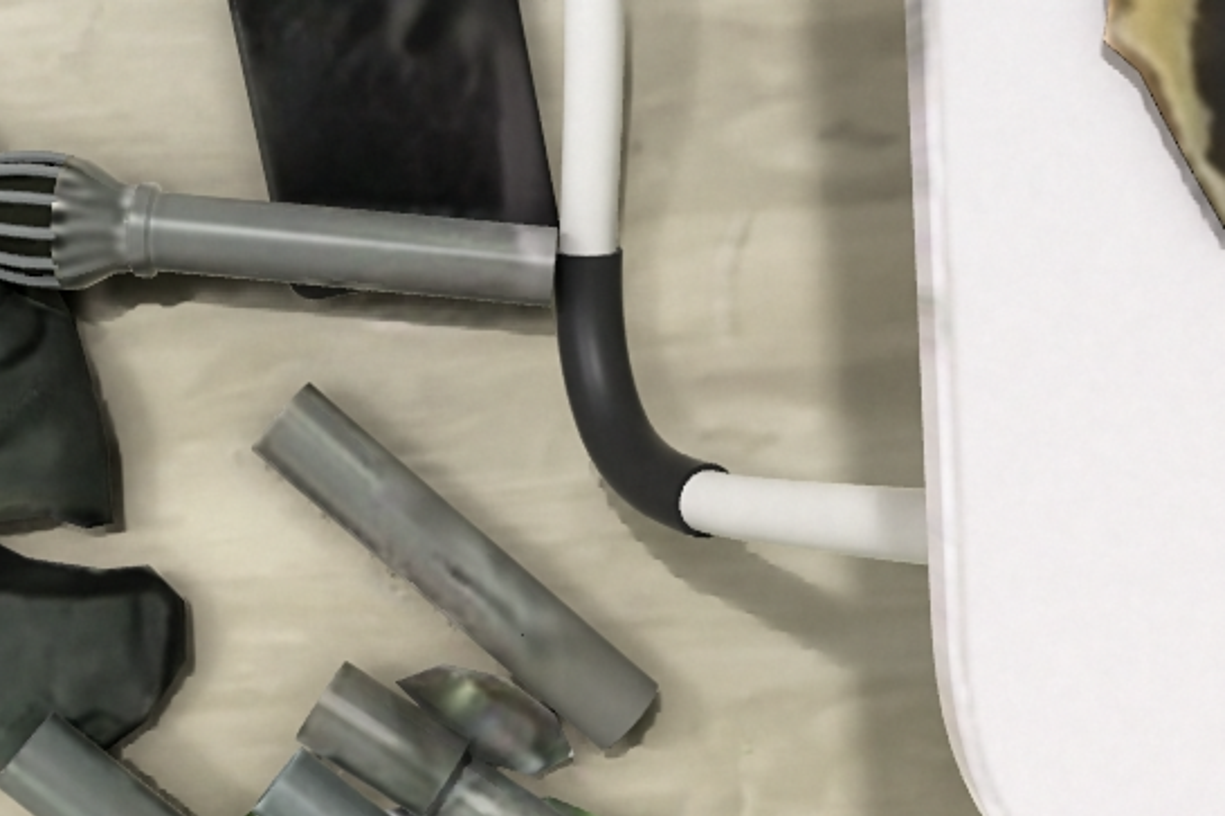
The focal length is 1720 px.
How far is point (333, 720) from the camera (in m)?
0.473
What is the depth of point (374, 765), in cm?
47.4
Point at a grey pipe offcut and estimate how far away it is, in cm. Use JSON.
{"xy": [434, 756], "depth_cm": 47.4}
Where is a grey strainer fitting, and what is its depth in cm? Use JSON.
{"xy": [147, 232], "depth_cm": 45.3}
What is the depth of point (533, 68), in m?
0.474
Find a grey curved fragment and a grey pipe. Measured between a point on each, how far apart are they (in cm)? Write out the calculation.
Grey curved fragment: pixel (531, 738), depth ≈ 48.8 cm
Grey pipe: pixel (455, 585), depth ≈ 47.2 cm
Gap in the image plane ≈ 4.9 cm
Depth gap = 48.8 - 47.2 = 1.6 cm
Total distance = √(gap in the image plane² + depth gap²) = √(4.9² + 1.6²) = 5.2 cm
